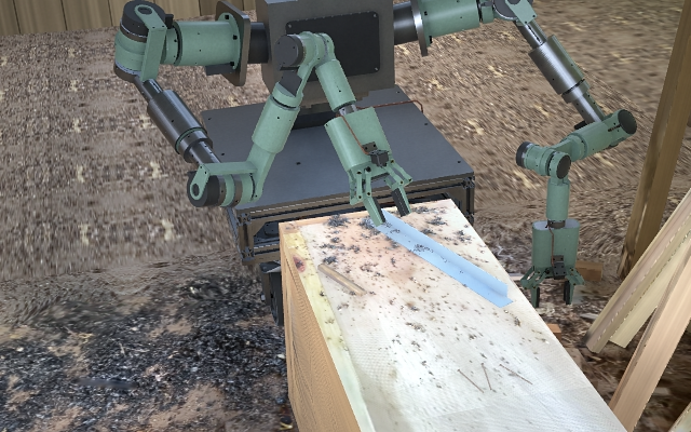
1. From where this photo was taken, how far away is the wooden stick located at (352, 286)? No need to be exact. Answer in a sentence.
From where the picture was taken, the wooden stick located at (352, 286) is about 1.7 m away.
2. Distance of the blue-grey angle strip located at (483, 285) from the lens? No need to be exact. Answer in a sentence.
The camera depth at the blue-grey angle strip located at (483, 285) is 1.7 m.
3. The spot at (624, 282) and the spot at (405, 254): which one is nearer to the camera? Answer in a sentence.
Of the two, the spot at (624, 282) and the spot at (405, 254), the one nearest the camera is the spot at (405, 254).
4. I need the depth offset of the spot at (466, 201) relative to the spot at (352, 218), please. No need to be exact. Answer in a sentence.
Depth-wise, the spot at (466, 201) exceeds the spot at (352, 218) by 0.3 m.
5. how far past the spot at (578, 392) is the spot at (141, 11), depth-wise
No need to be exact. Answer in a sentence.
Depth-wise, the spot at (141, 11) exceeds the spot at (578, 392) by 0.6 m.
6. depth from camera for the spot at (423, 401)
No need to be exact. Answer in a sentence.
The estimated depth of the spot at (423, 401) from the camera is 1.4 m.
